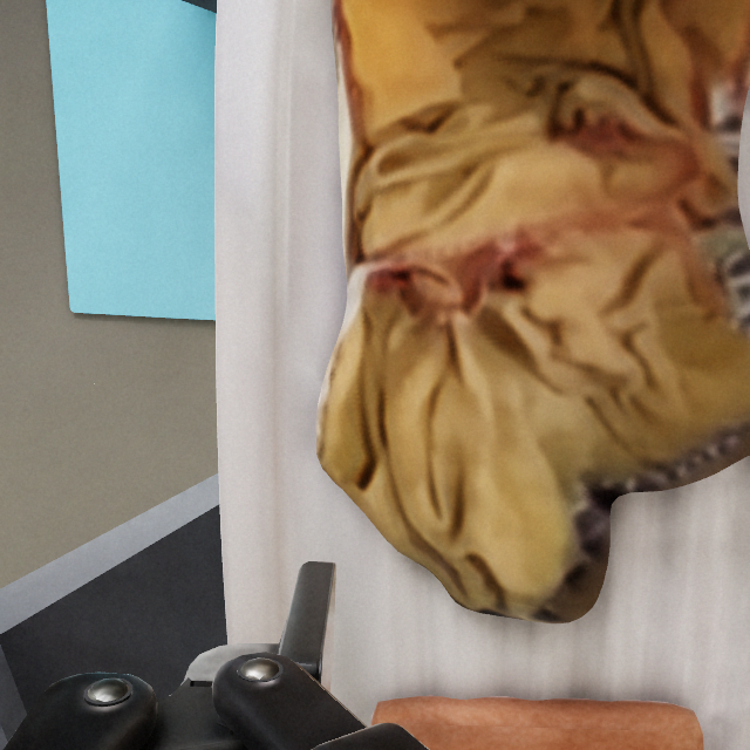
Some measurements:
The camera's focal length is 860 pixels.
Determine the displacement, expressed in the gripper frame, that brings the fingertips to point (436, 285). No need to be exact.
0.02 m left / 0.05 m up / 0.07 m forward
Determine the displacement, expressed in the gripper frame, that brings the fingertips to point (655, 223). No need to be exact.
0.04 m right / 0.07 m up / 0.07 m forward
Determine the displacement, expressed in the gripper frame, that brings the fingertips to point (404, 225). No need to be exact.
0.03 m left / 0.07 m up / 0.07 m forward
